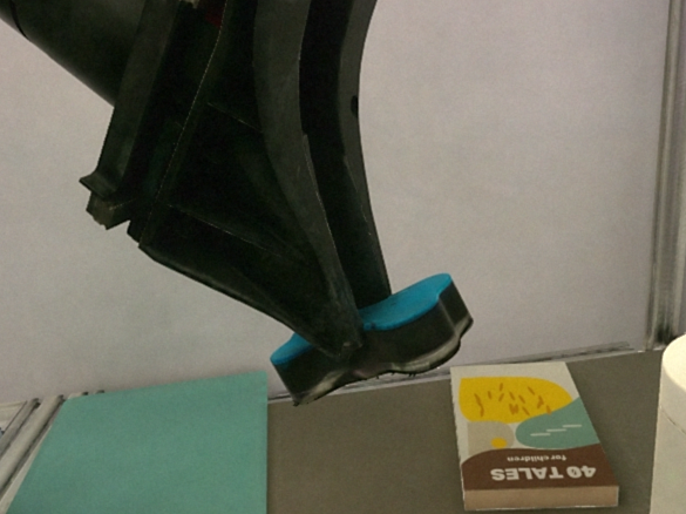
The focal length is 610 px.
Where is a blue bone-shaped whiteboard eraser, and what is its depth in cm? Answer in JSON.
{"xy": [437, 320], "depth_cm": 19.6}
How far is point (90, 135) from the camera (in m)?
0.666
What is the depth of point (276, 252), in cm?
20.2
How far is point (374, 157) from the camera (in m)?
0.701
